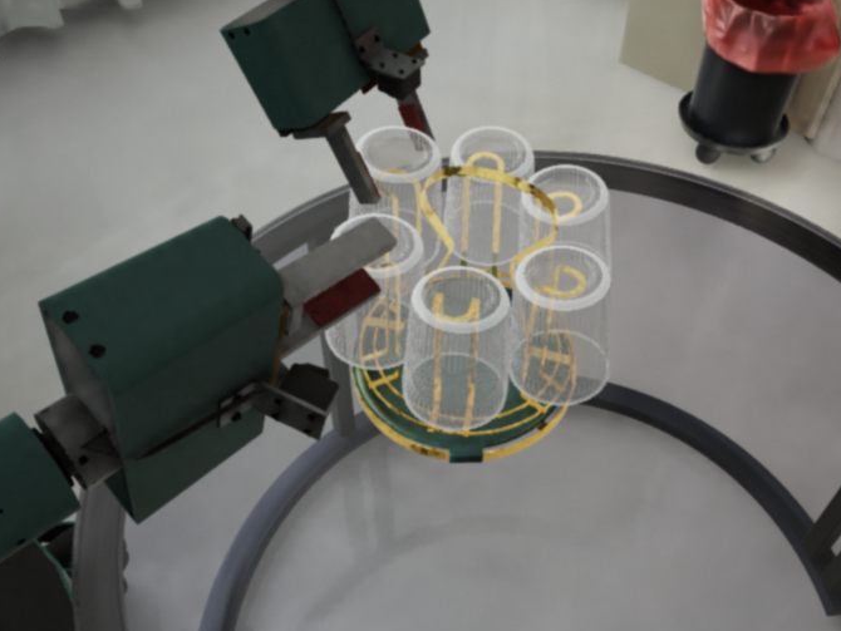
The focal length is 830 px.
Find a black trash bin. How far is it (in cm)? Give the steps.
Pixel: (755, 6)
Opposite edges: (703, 50), (824, 64)
Size in pixels = √((824 − 703)² + (64 − 50)²) = 122 px
Real size ≈ 21.9 cm
Depth = focal length × real size ÷ size in pixels = 830 × 21.9 ÷ 122 = 149.0 cm
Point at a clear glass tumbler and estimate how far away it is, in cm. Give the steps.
Pixel: (466, 325)
Opposite edges: (452, 430), (460, 266)
Size in pixels = √((460 − 452)² + (430 − 266)²) = 164 px
Real size ≈ 11.7 cm
Depth = focal length × real size ÷ size in pixels = 830 × 11.7 ÷ 164 = 59.2 cm
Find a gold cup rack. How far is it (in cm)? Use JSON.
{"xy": [443, 172], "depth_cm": 57.9}
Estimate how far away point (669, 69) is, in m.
1.844
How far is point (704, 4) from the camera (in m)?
1.502
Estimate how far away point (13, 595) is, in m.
0.755
